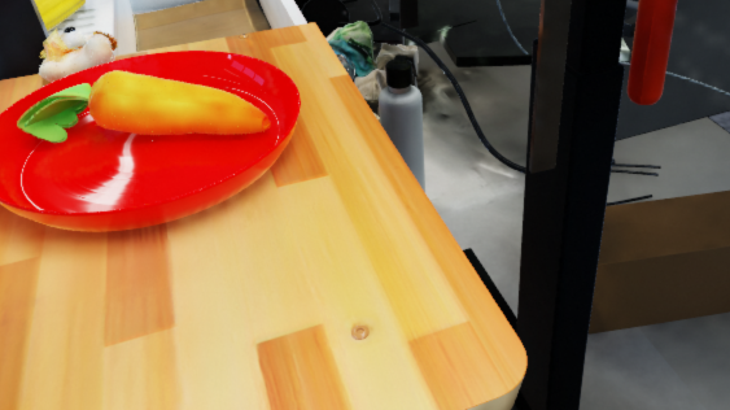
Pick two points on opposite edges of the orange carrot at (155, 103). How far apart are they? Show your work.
Actual size ~ 12.8 cm
Opposite edges: (28, 109), (244, 99)
Size in pixels = sqrt((244 - 28)**2 + (109 - 99)**2) = 216 px
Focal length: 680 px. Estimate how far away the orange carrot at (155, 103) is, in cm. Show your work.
Depth = focal length * actual size / size in pixels = 680 * 12.8 / 216 = 40.3 cm
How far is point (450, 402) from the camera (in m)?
0.27
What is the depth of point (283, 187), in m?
0.38
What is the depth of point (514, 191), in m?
1.29
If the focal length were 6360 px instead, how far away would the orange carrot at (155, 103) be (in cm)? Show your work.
Depth = focal length * actual size / size in pixels = 6360 * 12.8 / 216 = 376.9 cm
